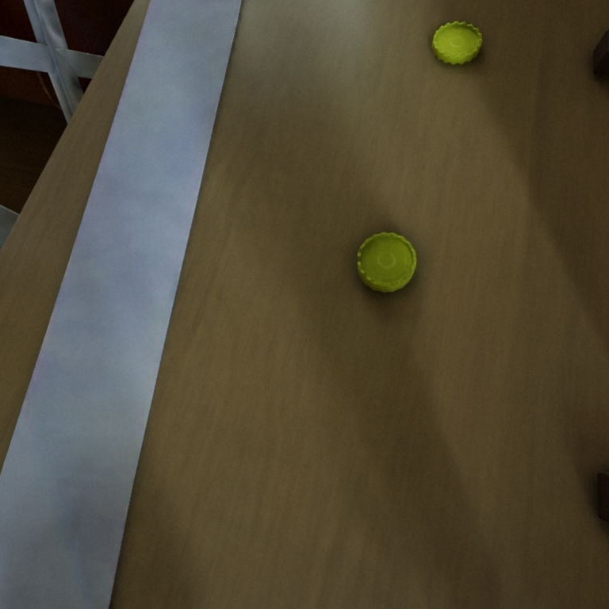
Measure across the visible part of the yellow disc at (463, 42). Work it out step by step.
Actual size ≈ 3.2 cm
Edge pixels: (432, 42), (481, 42)
Apparent size = 481 - 432 = 49 px
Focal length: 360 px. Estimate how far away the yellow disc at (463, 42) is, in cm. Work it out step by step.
Depth = focal length × actual size / apparent size = 360 × 3.2 / 49 = 23.5 cm
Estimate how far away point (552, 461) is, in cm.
17.0
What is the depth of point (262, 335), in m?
0.199
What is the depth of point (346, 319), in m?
0.198
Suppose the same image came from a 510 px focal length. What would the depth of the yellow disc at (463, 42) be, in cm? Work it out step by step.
Depth = focal length × actual size / apparent size = 510 × 3.2 / 49 = 33.3 cm
